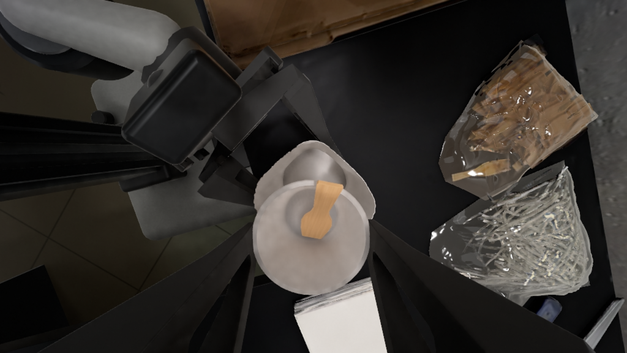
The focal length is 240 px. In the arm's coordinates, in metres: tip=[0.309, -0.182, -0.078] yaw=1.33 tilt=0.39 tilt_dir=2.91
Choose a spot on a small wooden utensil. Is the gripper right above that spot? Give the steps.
Small wooden utensil: pixel (310, 227)
Going straight down, the gripper lands at: (311, 221)
Error right in the image ≈ -0.001 m
Error up in the image ≈ -0.005 m
Image right, in the arm's axes = (cos(yaw), sin(yaw)) = (cos(1.33), sin(1.33)) = (0.238, 0.971)
Image up, in the arm's axes = (-sin(yaw), cos(yaw)) = (-0.971, 0.238)
Move = error right × image right + error up × image up = -0.001 × (0.238, 0.971) + (-0.005) × (-0.971, 0.238) = (0.005, -0.002) m
Target = tip + move = (0.309, -0.182) + (0.005, -0.002) = (0.314, -0.184) m
Distance to move = √(0.005² + (-0.002)²) = 0.005 m
Lined up (within 0.02 m)? 0.005 < 0.02, so yes
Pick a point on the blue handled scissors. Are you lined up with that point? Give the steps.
Blue handled scissors: pixel (616, 304)
Going straight down, the gripper lands at: (311, 221)
Error right in the image ≈ 0.335 m
Error up in the image ≈ -0.141 m
Image right, in the arm's axes = (cos(yaw), sin(yaw)) = (cos(1.33), sin(1.33)) = (0.238, 0.971)
Image up, in the arm's axes = (-sin(yaw), cos(yaw)) = (-0.971, 0.238)
Move = error right × image right + error up × image up = 0.335 × (0.238, 0.971) + (-0.141) × (-0.971, 0.238) = (0.217, 0.292) m
Target = tip + move = (0.309, -0.182) + (0.217, 0.292) = (0.526, 0.110) m
Distance to move = √(0.217² + 0.292²) = 0.364 m
Lined up (within 0.02 m)? 0.364 ≥ 0.02, so no
